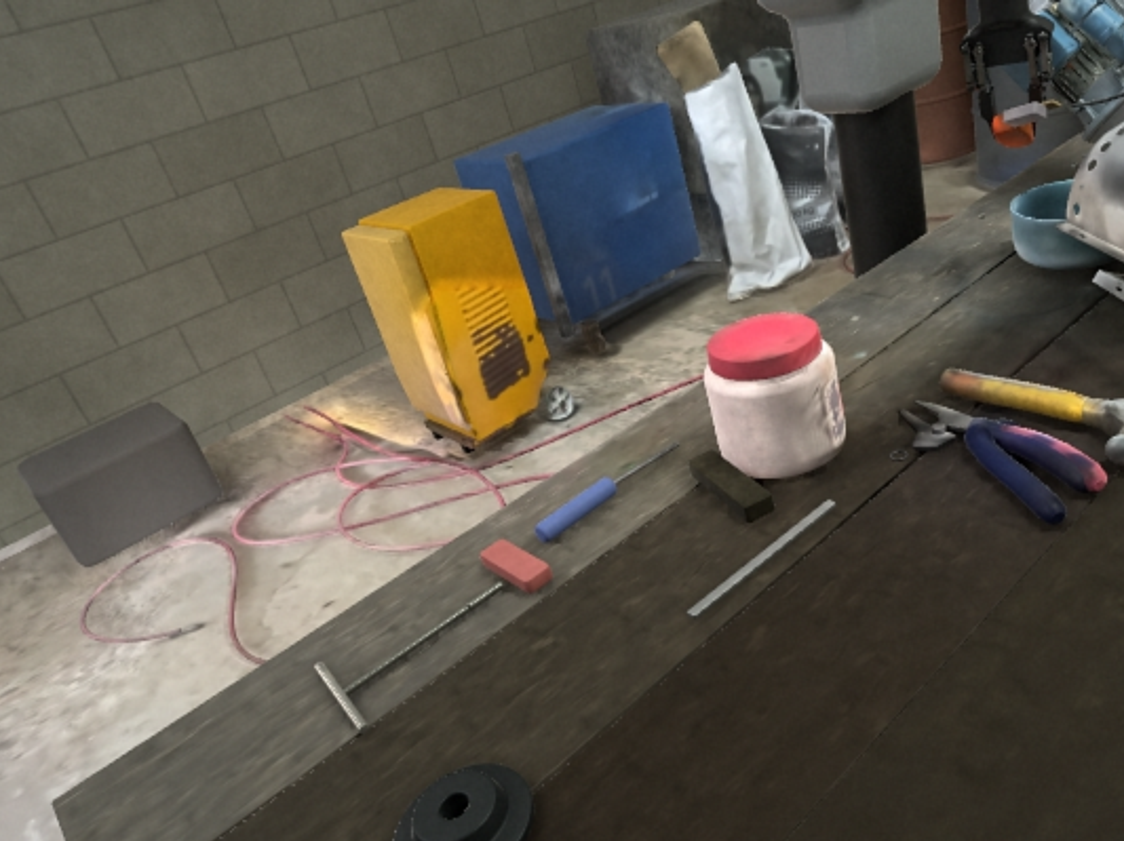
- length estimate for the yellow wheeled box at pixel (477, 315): 75.0 cm
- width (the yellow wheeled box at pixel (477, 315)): 47.2 cm
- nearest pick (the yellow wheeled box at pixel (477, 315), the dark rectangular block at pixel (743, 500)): the dark rectangular block
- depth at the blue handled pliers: 68.6 cm
